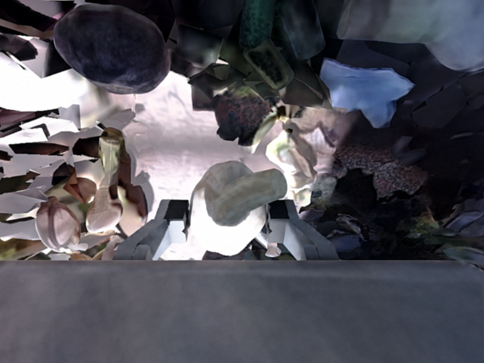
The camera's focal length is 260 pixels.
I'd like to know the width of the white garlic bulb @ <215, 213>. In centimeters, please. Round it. 4 centimeters
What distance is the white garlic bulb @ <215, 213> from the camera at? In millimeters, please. 124 millimeters
